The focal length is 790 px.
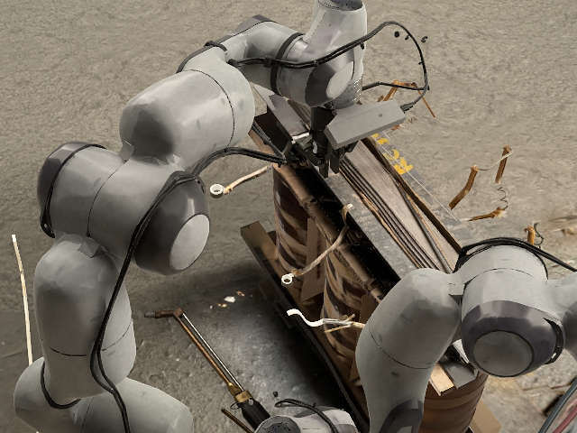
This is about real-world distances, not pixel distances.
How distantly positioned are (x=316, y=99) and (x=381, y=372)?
39.7cm

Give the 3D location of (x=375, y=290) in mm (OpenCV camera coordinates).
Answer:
(163, 138, 1485)

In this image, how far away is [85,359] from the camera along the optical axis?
2.990 feet

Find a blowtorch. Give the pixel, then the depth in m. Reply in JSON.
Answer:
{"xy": [252, 415], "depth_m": 1.801}

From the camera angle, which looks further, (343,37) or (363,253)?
(363,253)

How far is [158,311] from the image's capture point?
2.006 metres

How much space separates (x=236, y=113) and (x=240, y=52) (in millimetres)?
222

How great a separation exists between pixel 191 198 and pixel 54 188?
16.4 cm

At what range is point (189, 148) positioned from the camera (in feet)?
2.948

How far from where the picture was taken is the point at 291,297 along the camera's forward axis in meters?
1.919

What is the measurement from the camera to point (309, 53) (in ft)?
3.694

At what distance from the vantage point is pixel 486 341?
3.067 ft

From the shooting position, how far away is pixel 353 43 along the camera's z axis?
3.615 ft

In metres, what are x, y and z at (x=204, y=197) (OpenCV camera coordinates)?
(-0.095, -0.022, 0.889)

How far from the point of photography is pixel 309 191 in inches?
65.47

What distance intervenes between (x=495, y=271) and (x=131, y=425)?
50.3cm

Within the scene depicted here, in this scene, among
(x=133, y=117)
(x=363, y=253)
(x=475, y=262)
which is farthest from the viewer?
(x=363, y=253)

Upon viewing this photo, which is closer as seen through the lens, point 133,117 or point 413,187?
point 133,117
